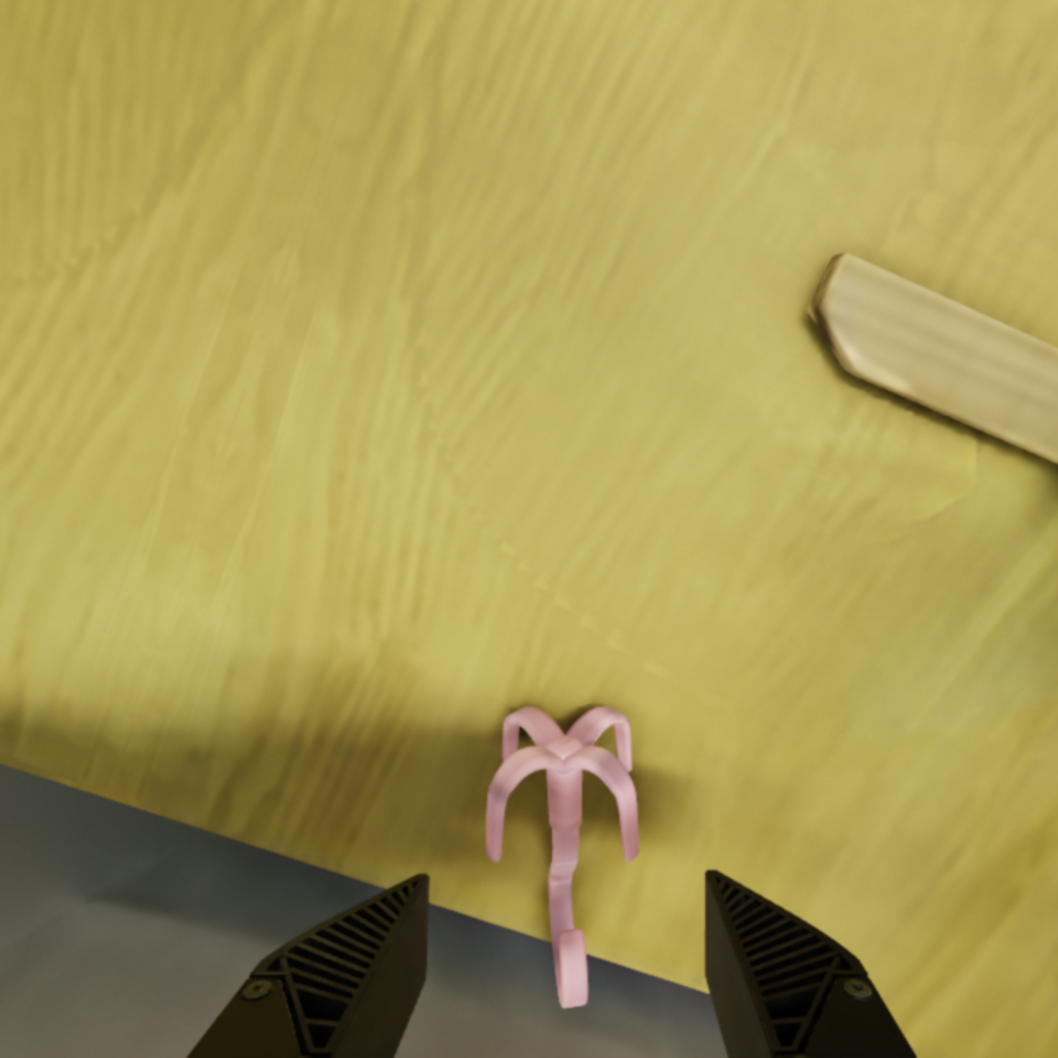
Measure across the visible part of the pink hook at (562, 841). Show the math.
Real size ≈ 10.2 cm
Edges: (562, 732), (562, 1007)
Size in the image = 1007 − 732 = 275 px
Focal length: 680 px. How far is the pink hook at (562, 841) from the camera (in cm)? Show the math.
Depth = focal length × real size ÷ size in the image = 680 × 10.2 ÷ 275 = 25.2 cm
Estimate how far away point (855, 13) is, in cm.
20.6
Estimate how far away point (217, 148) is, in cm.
21.6
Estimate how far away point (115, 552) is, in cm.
25.2
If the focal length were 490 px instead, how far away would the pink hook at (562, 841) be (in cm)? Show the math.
Depth = focal length × real size ÷ size in the image = 490 × 10.2 ÷ 275 = 18.2 cm
